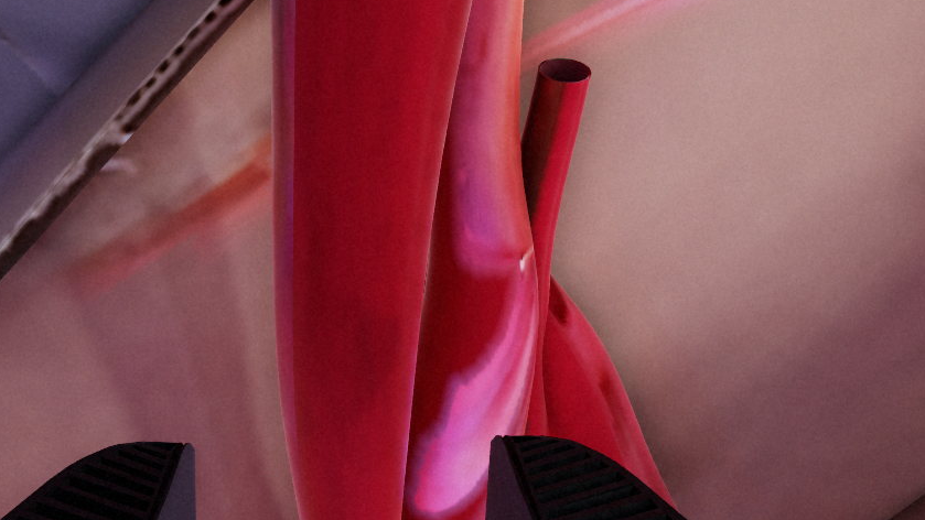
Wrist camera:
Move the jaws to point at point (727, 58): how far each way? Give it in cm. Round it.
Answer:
7 centimeters right / 5 centimeters up
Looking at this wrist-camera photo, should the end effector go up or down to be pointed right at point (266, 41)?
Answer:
up
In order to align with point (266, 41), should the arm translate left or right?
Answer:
left
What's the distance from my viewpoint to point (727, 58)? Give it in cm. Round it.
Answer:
19 centimeters
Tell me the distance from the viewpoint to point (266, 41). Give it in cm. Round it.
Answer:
17 centimeters
